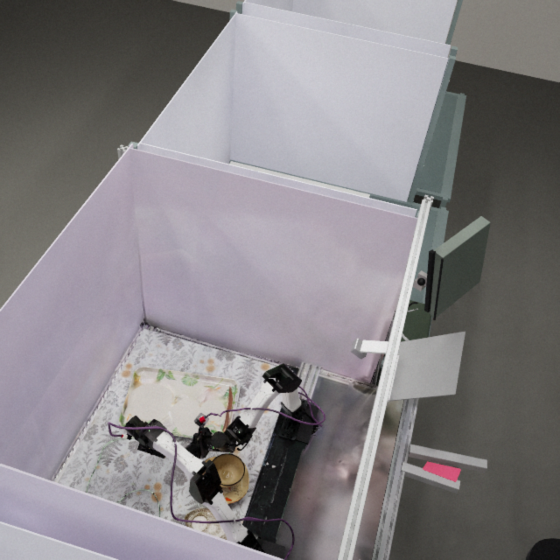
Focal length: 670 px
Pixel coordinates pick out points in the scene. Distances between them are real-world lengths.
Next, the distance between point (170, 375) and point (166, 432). roughly 0.66m
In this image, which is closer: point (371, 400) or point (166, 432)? The nearer one is point (166, 432).
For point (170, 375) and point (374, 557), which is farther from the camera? Probably point (170, 375).
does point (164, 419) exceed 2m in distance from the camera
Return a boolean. true
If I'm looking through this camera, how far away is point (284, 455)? It's about 2.67m away.
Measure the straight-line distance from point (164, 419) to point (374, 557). Estimated: 0.96m.
